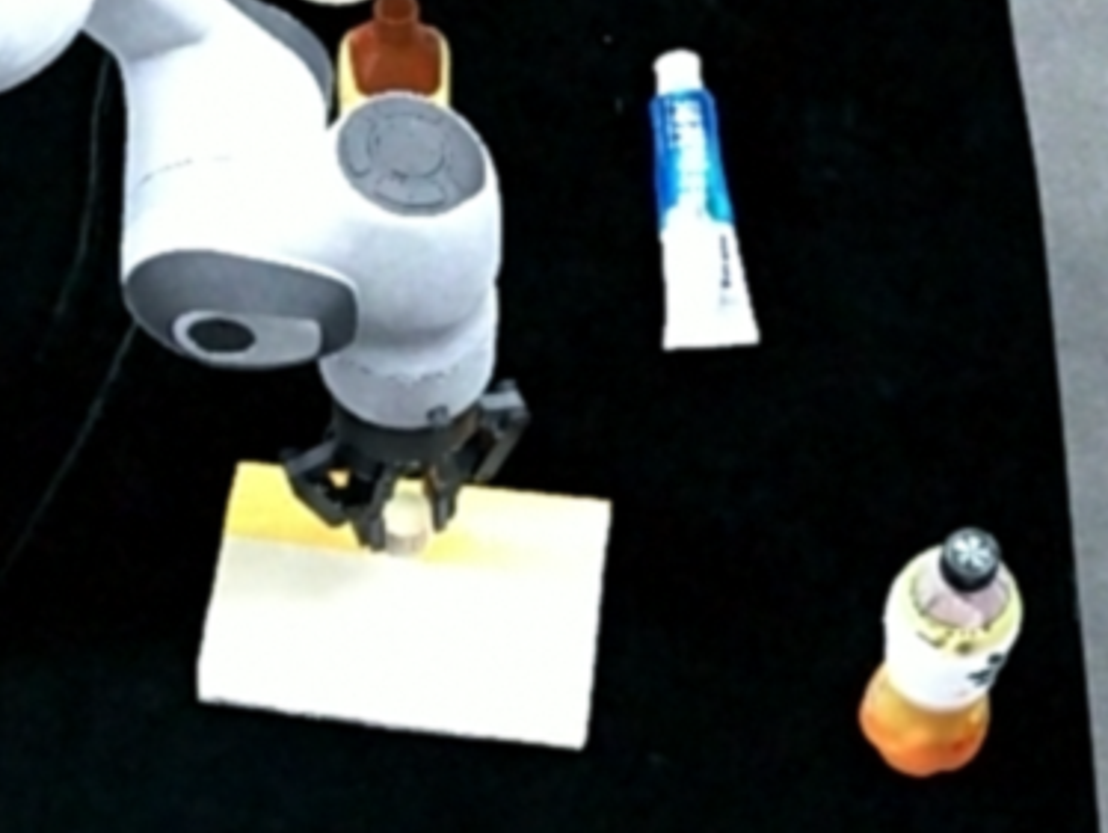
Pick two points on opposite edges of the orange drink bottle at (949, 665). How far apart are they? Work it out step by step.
True size ~ 6.0 cm
Endpoints: (886, 649), (995, 678)
Size in the image = sqrt((995 - 886)**2 + (678 - 649)**2) = 113 px
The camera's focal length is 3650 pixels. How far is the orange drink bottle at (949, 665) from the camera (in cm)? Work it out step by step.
Distance from the camera = focal length * true size / size in the image = 3650 * 6.0 / 113 = 193.8 cm
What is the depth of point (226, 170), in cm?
170.1
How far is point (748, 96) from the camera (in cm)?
223.7
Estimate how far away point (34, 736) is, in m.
1.98
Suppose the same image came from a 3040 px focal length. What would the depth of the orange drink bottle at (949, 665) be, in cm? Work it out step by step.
Distance from the camera = focal length * true size / size in the image = 3040 * 6.0 / 113 = 161.4 cm
